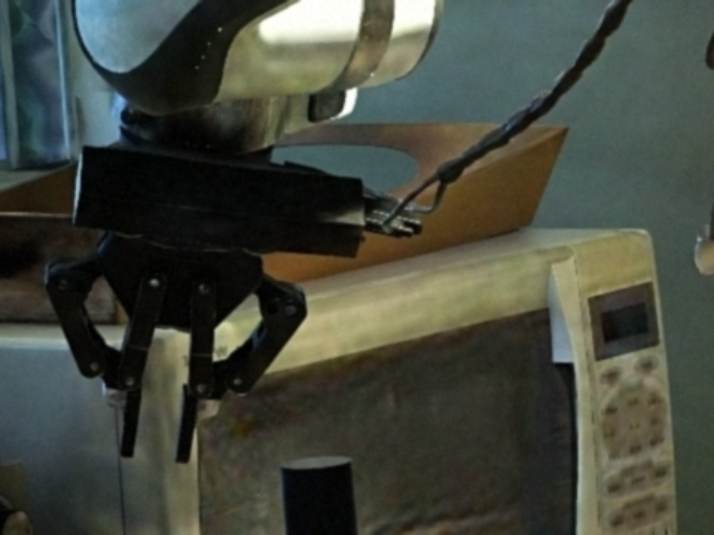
What distance separates the point at (397, 503) from the camera? Roughly is fine.
226 cm
What distance separates the point at (607, 303) from the camera? Roughly is fine.
244 cm
What distance separates the point at (20, 253) from the camera? Roughly is fine.
217 cm
What distance separates the point at (339, 174) from the camera? Roughly is fine.
277 cm
